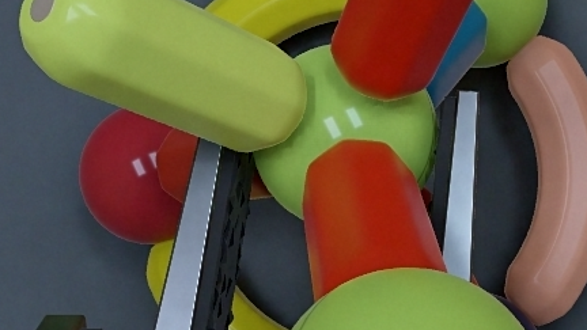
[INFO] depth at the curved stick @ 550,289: 28.4 cm
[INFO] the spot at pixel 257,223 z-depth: 31.9 cm
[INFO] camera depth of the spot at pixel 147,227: 29.4 cm
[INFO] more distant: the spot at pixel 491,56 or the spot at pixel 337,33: The spot at pixel 491,56
